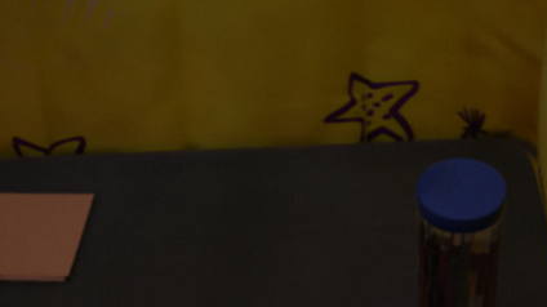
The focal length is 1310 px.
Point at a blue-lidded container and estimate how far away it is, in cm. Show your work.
Pixel: (449, 283)
Edge pixels: (415, 257), (500, 260)
Span in pixels = √((500 − 415)² + (260 − 257)²) = 85 px
Real span ≈ 6.6 cm
Depth = focal length × real span ÷ span in pixels = 1310 × 6.6 ÷ 85 = 101.7 cm
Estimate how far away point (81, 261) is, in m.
1.206
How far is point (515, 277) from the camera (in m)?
1.196
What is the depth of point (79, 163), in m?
1.314
